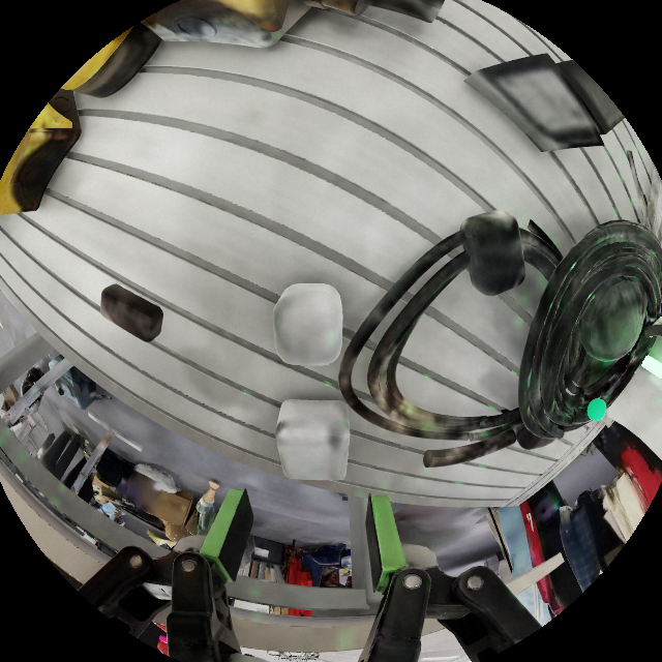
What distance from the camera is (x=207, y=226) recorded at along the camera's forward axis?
0.10 metres

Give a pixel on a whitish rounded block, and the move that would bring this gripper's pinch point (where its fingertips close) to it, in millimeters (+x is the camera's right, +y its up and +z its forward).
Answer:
(301, 439), offset (-4, 25, 21)

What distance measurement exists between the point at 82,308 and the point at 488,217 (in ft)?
0.81

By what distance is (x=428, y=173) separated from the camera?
0.287 ft

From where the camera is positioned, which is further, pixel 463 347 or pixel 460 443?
pixel 460 443

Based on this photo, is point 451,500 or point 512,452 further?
point 451,500

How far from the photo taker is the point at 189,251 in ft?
0.34

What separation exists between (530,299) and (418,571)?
14.2cm

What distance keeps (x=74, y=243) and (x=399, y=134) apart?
7.77 inches

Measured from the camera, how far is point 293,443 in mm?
114

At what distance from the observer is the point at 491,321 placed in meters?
0.12

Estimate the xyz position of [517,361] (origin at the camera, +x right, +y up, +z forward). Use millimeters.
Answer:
(120, -20, 130)

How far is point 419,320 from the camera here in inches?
4.64

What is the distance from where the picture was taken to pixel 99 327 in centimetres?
12.0

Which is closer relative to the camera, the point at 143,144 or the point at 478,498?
the point at 143,144

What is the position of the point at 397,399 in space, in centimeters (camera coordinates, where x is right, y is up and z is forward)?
(3.7, -3.8, 13.1)

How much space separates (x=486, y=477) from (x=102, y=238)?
14.64 inches

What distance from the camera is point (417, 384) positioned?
135 millimetres
